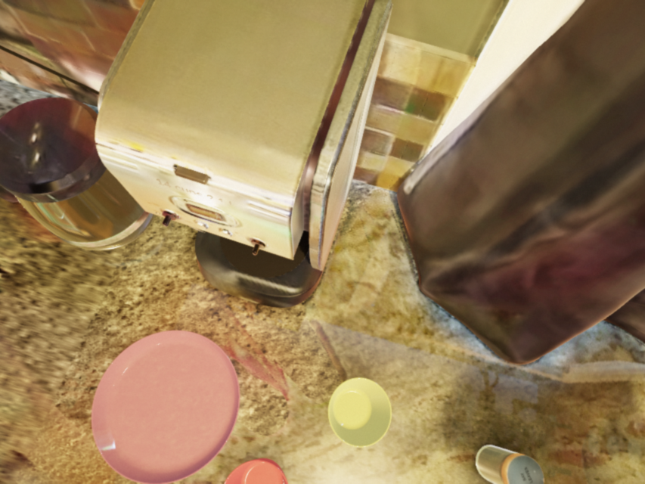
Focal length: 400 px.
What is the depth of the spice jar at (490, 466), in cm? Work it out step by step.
Physical size ≈ 4.4 cm
Edges: (486, 479), (499, 446)
Size in pixels = √((499 − 486)² + (479 − 446)²) = 35 px
Distance from the camera = focal length × physical size ÷ size in pixels = 400 × 4.4 ÷ 35 = 50.3 cm
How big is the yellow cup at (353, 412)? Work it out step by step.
Physical size ≈ 7.6 cm
Edges: (328, 412), (391, 412)
Size in pixels = 391 − 328 = 63 px
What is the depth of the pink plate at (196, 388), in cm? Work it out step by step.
Physical size ≈ 18.5 cm
Edges: (92, 407), (238, 407)
Size in pixels = 238 − 92 = 146 px
Distance from the camera = focal length × physical size ÷ size in pixels = 400 × 18.5 ÷ 146 = 50.7 cm
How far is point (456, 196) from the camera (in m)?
0.523
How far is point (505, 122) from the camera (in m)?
0.423
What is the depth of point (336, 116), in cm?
31.1
